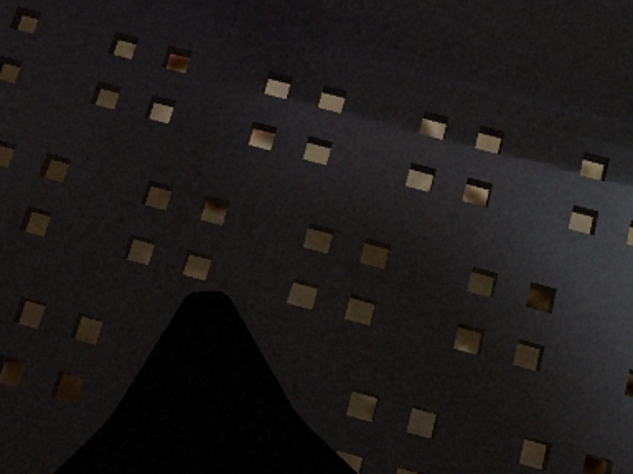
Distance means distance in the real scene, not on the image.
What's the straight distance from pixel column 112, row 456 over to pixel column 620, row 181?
roughly 10 centimetres

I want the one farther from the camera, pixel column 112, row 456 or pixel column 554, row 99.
pixel column 554, row 99

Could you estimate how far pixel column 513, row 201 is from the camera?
roughly 15 centimetres

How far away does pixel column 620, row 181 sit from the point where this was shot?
roughly 15 centimetres

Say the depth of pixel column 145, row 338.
roughly 14 centimetres

